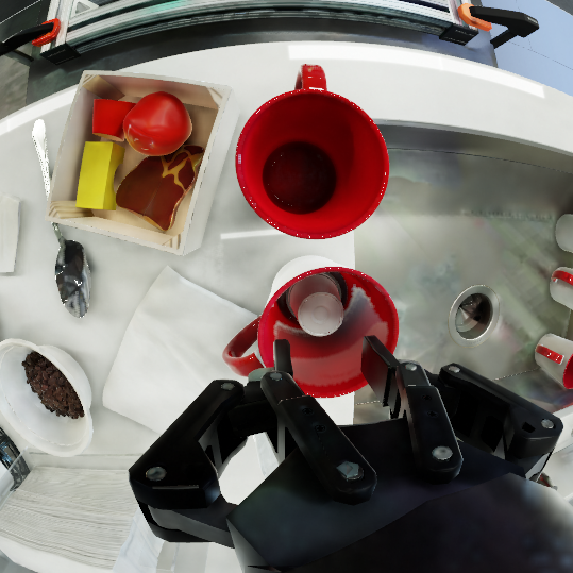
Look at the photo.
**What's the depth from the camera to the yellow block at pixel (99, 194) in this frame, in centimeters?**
I'd say 23.5 cm.

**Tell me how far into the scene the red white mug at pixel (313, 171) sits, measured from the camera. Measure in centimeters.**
I'd estimate 26.9 cm.

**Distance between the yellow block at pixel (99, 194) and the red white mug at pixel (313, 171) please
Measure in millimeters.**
Looks like 187 mm.

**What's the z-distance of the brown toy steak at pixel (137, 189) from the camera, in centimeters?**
Looks like 25.4 cm.

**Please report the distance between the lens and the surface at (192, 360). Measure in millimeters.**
Depth: 294 mm.

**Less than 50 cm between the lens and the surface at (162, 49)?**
Yep

